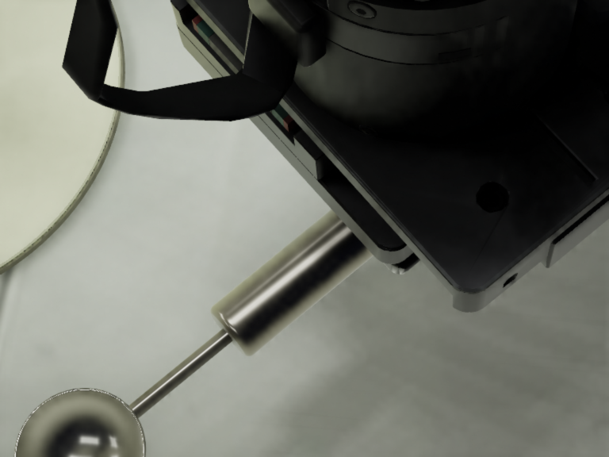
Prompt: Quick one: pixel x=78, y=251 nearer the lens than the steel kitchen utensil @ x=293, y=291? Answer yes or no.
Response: No.

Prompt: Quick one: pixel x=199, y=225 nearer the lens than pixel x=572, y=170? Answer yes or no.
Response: No.

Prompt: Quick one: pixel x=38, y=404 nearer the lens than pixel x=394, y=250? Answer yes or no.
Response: No.

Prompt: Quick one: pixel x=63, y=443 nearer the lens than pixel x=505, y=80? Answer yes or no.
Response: No.

